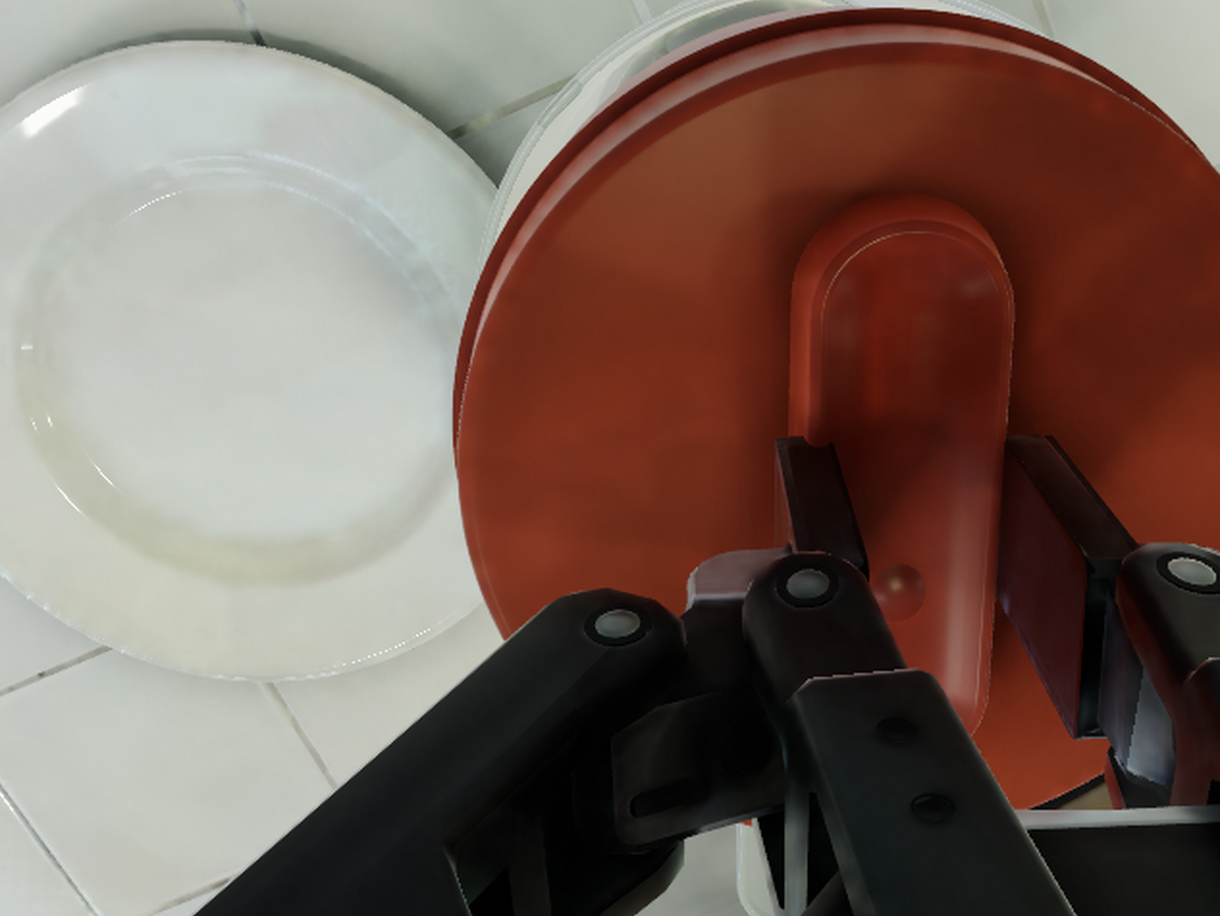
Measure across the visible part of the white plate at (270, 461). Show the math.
Physical size: about 20.9 cm
Edges: (179, 671), (203, 40)
Size in pixels = sqrt((203 - 179)^2 + (671 - 40)^2) = 631 px
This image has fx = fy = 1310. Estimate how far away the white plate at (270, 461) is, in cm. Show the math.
Depth = focal length * physical size / size in pixels = 1310 * 20.9 / 631 = 43.4 cm
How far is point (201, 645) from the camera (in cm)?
44.0
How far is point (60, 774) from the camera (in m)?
0.48
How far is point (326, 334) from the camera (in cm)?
42.2
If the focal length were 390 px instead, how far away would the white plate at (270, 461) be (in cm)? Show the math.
Depth = focal length * physical size / size in pixels = 390 * 20.9 / 631 = 12.9 cm
